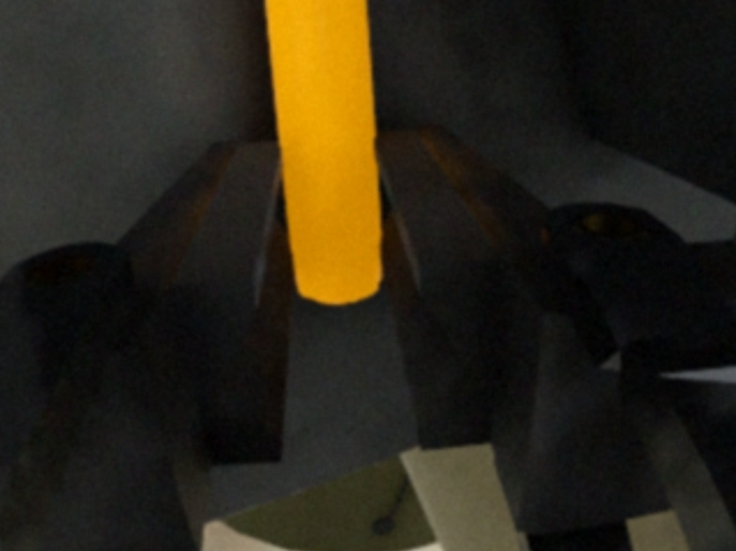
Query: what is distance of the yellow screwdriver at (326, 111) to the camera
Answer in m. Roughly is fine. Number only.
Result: 0.09
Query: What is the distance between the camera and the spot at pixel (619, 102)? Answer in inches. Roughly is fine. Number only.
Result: 5
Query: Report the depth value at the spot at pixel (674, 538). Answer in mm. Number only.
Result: 230
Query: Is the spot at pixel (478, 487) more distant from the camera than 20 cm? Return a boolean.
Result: True
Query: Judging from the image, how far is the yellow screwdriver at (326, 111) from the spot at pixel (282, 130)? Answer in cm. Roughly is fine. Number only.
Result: 1
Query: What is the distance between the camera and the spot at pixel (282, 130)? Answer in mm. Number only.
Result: 96
